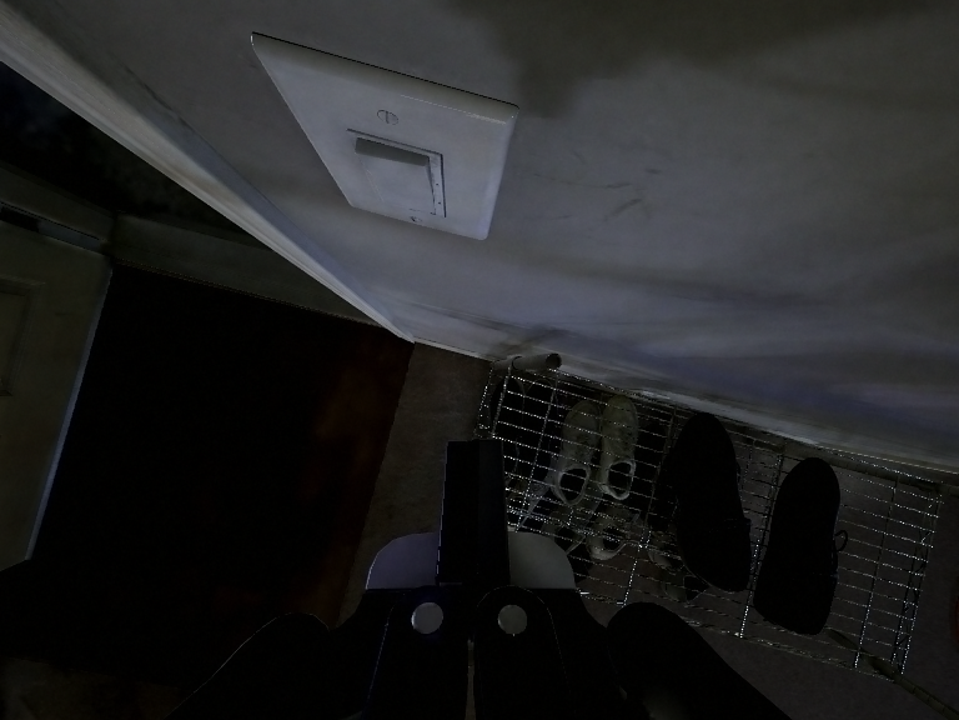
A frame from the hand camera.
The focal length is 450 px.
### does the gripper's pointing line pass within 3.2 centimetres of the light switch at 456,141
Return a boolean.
false

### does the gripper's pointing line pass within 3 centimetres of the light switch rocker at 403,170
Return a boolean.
false

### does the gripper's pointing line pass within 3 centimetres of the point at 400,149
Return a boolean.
false

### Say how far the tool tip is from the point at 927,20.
12.3 centimetres, roughly.

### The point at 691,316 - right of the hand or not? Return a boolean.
true

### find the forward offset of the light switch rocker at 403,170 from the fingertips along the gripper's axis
It's 10.3 centimetres.

